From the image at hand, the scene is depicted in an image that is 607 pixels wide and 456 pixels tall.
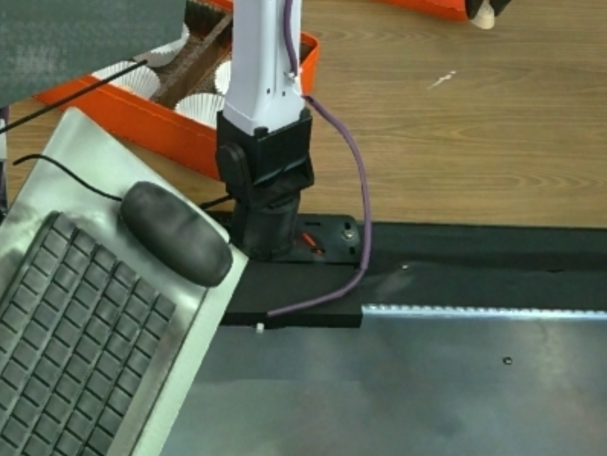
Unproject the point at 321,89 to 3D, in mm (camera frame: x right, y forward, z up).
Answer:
(19, 2751, 149)

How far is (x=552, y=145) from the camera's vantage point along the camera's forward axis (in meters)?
2.740

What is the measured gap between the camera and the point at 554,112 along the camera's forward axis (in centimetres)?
278.3

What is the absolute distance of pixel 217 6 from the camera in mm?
2749

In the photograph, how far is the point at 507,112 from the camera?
277.1cm

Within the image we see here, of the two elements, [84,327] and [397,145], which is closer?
[84,327]

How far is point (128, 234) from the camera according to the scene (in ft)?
6.596

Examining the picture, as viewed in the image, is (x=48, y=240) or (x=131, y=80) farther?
(x=131, y=80)

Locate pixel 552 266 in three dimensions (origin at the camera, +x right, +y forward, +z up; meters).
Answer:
(0.252, 2.598, -0.038)

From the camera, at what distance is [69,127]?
79.76 inches

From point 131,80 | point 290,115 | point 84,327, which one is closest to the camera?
point 84,327

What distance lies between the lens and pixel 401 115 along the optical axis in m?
2.740

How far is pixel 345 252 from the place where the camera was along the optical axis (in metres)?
2.536

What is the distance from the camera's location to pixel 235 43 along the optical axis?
2404 mm

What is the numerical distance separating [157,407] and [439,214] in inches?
29.79

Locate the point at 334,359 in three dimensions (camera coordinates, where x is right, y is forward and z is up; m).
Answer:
(0.030, 2.458, -0.126)

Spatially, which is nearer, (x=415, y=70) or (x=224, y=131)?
(x=224, y=131)

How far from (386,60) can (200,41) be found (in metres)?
0.205

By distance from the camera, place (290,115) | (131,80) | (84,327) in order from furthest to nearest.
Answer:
(131,80) > (290,115) > (84,327)

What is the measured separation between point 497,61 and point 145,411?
39.92 inches

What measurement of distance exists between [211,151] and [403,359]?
0.306m

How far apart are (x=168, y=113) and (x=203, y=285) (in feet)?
1.979

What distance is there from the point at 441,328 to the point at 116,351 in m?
0.657
